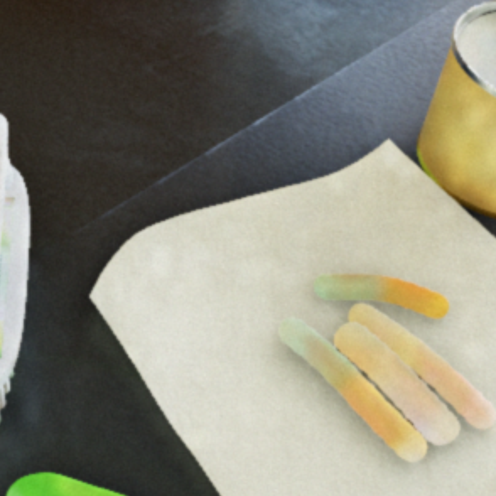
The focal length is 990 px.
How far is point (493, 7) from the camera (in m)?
0.439
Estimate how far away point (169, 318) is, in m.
0.363
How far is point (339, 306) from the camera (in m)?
0.380
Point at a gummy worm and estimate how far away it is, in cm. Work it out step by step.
Location: (405, 441)
Endpoints: (285, 320), (423, 456)
Span in the image = sqrt((423 - 285)^2 + (456 - 320)^2) = 194 px
True span ≈ 6.7 cm
Depth = focal length * true span / span in the image = 990 * 6.7 / 194 = 34.2 cm
